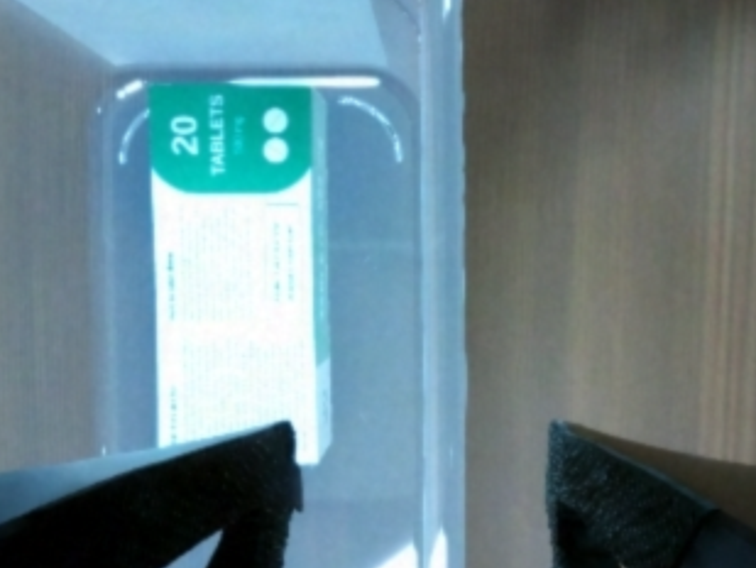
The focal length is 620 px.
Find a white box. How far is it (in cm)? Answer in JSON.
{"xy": [214, 268], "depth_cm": 19.3}
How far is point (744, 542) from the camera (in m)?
0.04
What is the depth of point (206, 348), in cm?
19.4
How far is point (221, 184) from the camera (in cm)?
19.2
